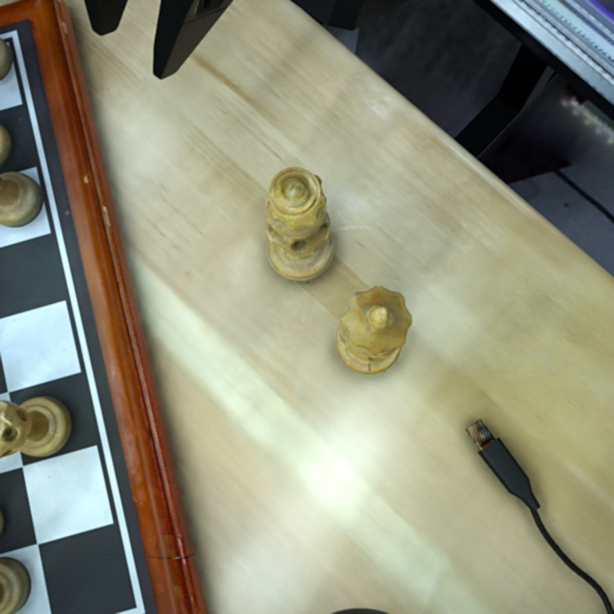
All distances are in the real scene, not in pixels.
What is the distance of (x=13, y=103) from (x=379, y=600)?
0.338m

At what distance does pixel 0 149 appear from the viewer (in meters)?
0.363

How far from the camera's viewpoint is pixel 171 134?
0.392m

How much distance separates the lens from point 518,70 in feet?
4.023

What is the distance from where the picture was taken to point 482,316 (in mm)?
365

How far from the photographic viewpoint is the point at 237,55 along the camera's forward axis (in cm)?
39.9

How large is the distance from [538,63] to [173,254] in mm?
1009

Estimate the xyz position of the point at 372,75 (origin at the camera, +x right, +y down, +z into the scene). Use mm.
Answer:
(39, -138, 394)

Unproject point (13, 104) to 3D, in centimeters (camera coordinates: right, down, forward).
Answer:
(-16.7, -11.5, 37.7)

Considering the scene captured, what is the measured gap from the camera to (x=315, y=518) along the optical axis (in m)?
0.350

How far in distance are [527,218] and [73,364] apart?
262 mm

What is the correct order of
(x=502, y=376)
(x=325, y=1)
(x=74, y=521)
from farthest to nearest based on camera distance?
(x=502, y=376)
(x=74, y=521)
(x=325, y=1)

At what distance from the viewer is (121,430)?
1.121 feet

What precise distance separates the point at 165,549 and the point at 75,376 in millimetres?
100

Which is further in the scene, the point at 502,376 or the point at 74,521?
the point at 502,376

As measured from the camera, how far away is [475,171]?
0.380 m
